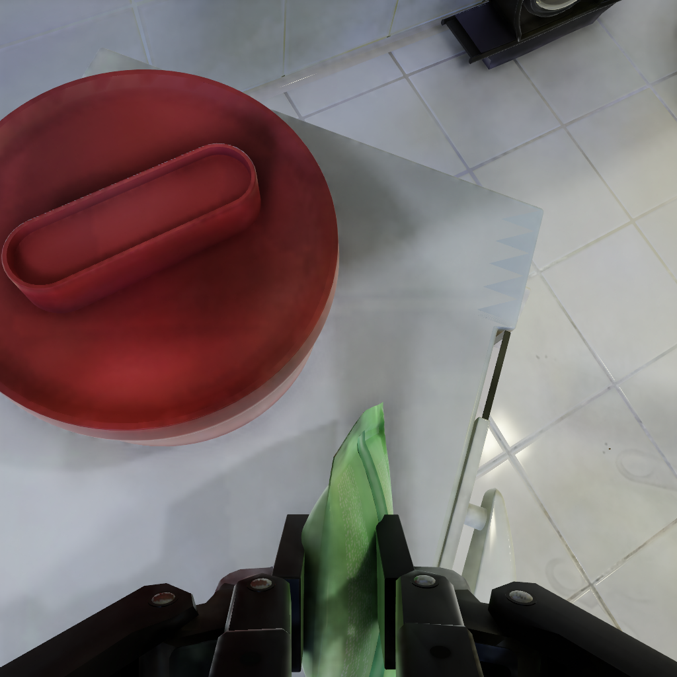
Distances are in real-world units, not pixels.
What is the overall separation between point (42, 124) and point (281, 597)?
16.0 cm

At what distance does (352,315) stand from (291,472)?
69 millimetres

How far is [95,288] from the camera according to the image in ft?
0.513

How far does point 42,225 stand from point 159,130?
51 mm

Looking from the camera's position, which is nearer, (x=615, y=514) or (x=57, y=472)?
(x=57, y=472)

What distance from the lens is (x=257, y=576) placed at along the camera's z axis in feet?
0.383

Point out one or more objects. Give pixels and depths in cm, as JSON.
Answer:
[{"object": "red round container", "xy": [210, 246], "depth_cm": 17.1}]

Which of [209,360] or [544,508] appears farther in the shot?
[544,508]

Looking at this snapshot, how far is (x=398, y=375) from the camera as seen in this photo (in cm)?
22.7

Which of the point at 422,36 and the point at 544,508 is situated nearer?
the point at 544,508

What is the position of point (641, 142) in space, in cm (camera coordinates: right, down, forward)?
(29.1, -18.8, 52.9)

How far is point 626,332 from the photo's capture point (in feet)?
1.544

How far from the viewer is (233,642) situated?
0.287ft

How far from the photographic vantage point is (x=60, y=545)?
19.4 cm

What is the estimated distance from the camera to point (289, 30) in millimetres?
446

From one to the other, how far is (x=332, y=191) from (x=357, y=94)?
0.303m

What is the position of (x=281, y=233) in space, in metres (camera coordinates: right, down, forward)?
(-0.018, -0.033, 0.175)

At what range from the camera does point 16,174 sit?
0.559 feet
